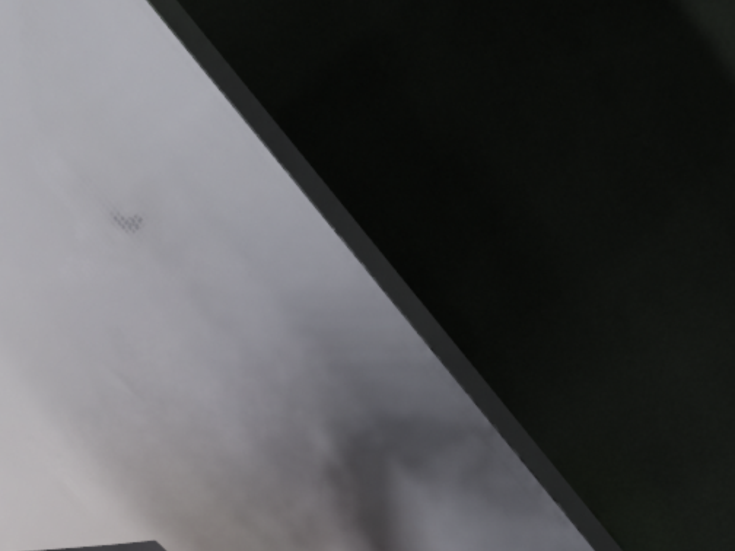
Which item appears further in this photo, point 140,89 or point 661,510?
point 661,510

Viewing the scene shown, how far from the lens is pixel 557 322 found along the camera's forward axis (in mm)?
897

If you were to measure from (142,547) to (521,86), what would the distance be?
2.446ft

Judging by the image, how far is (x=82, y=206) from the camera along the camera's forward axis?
0.716 feet

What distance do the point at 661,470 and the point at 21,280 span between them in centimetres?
85.6

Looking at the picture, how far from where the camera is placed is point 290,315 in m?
0.219

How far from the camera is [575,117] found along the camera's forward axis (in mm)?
843

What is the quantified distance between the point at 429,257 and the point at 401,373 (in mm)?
679

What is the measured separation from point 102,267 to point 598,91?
0.714 metres

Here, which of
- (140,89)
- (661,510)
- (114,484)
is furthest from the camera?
(661,510)

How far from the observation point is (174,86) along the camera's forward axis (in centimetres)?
20.8

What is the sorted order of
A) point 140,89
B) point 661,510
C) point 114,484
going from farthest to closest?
point 661,510
point 114,484
point 140,89

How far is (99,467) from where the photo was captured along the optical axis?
9.35 inches

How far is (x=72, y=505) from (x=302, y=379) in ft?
0.289

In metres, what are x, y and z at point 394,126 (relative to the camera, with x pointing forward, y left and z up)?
(0.865, -0.028, 0.162)

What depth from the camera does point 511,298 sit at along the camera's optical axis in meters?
0.896

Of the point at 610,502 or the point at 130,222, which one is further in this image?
the point at 610,502

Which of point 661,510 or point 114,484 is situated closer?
point 114,484

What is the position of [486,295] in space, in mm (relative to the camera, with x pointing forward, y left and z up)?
(898, -133, -23)

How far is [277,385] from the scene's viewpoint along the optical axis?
22.5 centimetres

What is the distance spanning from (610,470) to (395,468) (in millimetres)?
776

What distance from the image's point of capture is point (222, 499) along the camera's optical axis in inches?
9.26

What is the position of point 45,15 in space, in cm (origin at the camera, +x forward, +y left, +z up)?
(20.7, 8.6, 6.9)
